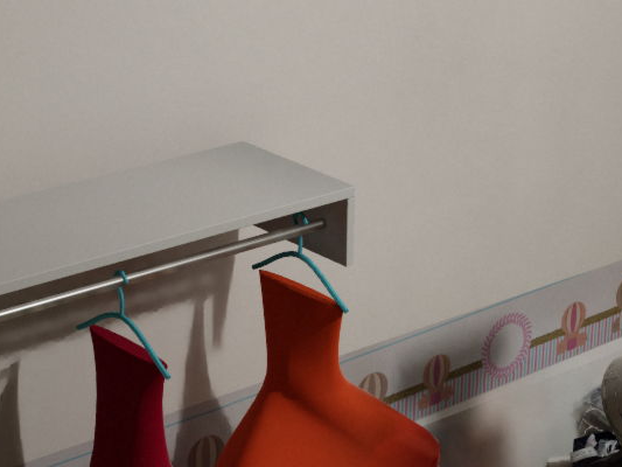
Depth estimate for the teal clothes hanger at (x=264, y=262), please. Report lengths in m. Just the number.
2.89

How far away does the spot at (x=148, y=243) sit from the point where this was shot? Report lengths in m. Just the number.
2.57

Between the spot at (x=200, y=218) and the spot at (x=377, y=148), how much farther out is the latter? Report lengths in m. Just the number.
0.49

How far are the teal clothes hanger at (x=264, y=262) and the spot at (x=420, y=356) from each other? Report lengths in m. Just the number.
0.54

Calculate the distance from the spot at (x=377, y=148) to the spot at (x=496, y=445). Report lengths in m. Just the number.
0.67

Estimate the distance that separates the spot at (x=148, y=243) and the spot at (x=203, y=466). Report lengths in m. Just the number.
0.62

